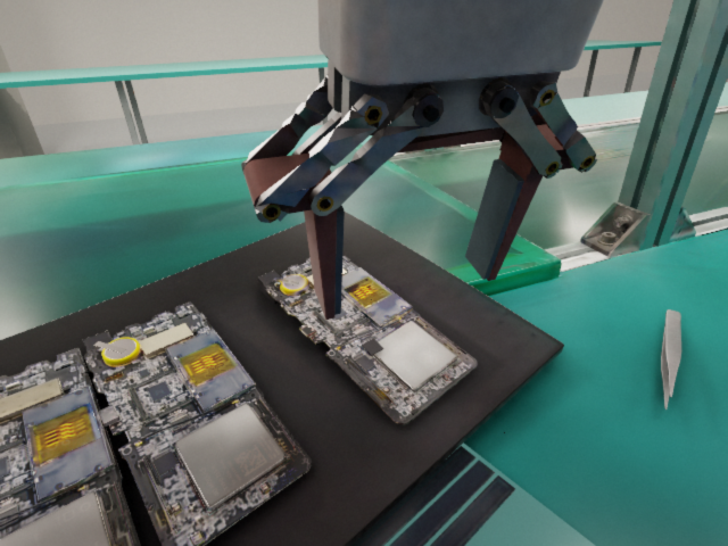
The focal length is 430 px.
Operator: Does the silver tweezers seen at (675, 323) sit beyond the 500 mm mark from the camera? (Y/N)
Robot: N.
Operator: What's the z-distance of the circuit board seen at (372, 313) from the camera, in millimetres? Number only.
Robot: 296
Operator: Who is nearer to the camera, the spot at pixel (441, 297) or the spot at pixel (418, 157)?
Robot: spot at pixel (441, 297)
